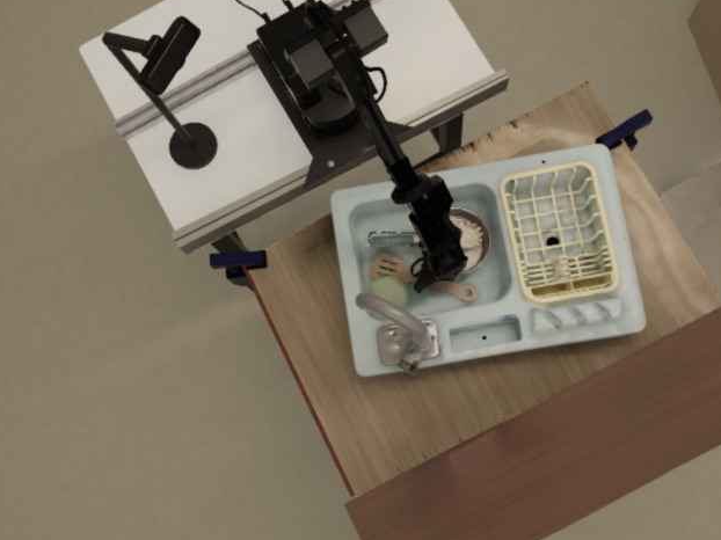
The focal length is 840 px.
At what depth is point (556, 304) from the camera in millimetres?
1134

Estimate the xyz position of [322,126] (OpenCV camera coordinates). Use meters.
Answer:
(-0.055, -0.211, 1.248)

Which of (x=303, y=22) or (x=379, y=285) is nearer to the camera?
(x=379, y=285)

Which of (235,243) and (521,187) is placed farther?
(235,243)

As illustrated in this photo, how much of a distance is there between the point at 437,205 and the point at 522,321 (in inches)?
9.51

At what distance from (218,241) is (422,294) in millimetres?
494

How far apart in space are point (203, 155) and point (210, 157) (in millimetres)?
11

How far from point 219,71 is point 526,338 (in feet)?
2.07

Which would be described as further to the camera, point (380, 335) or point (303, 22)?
point (303, 22)

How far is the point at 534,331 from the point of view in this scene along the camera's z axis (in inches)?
43.93

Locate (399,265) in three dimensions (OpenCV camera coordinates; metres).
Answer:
(0.056, -0.006, 1.216)

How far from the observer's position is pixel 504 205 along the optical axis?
1161 millimetres

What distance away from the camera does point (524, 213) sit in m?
1.22

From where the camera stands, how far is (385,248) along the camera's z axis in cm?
123.1

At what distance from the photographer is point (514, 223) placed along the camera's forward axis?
121.7 cm

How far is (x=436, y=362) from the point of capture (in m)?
1.13

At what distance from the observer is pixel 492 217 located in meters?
1.20
